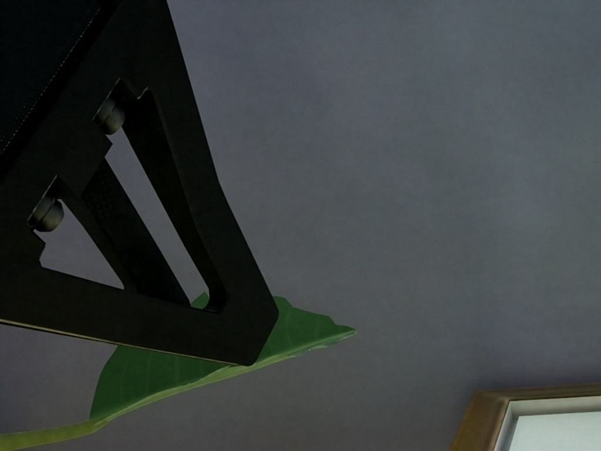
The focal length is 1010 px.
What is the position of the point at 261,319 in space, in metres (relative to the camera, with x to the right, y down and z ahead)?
(-0.008, 0.020, 0.215)

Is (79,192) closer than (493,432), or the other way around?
(79,192)

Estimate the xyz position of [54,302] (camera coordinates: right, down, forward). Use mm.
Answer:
(-42, 13, 172)

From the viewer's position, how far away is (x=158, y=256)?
23.8 centimetres

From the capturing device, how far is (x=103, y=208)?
0.23 metres

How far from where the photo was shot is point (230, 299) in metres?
0.21

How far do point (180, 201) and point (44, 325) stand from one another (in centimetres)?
4.0

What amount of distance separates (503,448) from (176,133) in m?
0.18

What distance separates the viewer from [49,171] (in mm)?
166

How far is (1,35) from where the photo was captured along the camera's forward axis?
0.479 feet

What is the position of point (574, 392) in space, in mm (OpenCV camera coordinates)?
(92, 56, 342)

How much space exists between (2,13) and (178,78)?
0.05m

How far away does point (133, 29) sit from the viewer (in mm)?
177

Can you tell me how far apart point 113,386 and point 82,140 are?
0.239 feet

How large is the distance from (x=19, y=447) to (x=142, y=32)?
0.09 m

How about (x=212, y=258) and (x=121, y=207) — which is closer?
(x=212, y=258)

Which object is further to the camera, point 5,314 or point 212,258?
point 212,258

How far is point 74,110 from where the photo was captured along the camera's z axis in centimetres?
16.9

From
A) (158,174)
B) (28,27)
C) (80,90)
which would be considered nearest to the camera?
(28,27)

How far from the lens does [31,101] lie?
0.490 ft

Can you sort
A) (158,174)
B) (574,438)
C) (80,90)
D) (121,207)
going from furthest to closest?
(574,438)
(121,207)
(158,174)
(80,90)

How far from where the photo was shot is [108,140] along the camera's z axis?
17.6 centimetres
